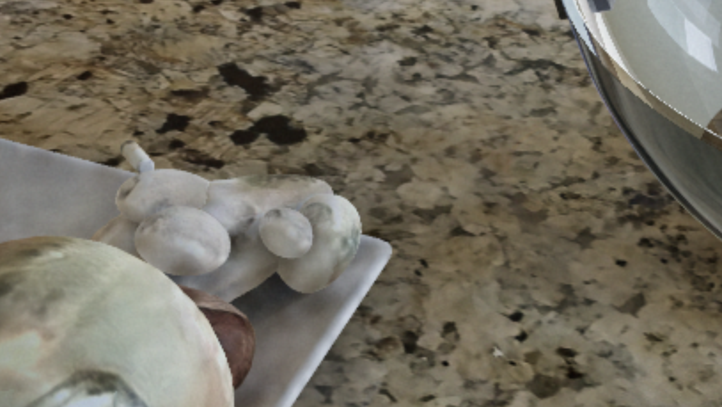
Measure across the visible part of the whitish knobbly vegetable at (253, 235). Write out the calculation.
Real span ≈ 7.2 cm
Opposite edges: (119, 208), (354, 256)
Apparent span = √((354 - 119)² + (256 - 208)²) = 240 px
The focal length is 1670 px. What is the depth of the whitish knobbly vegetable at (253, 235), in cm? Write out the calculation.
Distance = focal length · real span / apparent span = 1670 · 7.2 / 240 = 50.1 cm
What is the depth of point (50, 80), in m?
0.663
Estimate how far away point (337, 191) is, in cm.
61.4
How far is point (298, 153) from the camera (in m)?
0.633
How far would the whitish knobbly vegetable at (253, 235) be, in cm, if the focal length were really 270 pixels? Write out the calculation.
Distance = focal length · real span / apparent span = 270 · 7.2 / 240 = 8.1 cm
